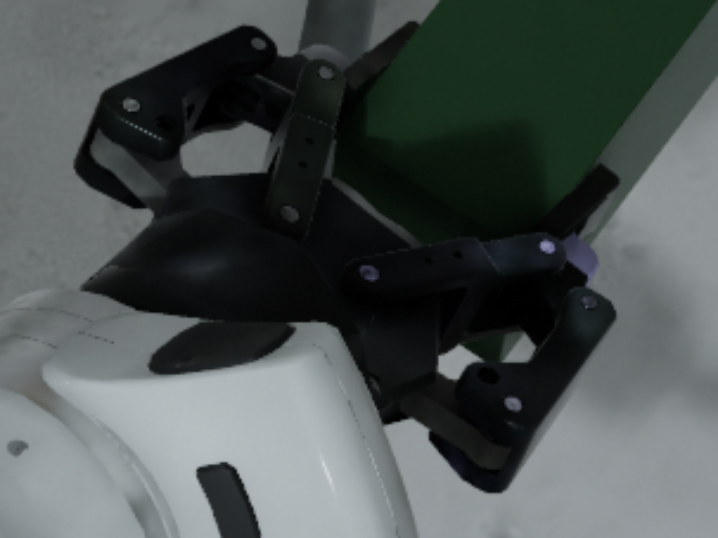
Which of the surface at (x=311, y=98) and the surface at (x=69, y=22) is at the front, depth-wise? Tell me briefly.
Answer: Going with the surface at (x=311, y=98).
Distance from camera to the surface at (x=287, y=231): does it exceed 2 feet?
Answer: Yes.
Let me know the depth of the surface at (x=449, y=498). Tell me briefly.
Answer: Around 5.3 feet.
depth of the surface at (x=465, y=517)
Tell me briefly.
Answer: Depth: 5.3 feet.
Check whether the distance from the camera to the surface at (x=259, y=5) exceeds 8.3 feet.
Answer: No.
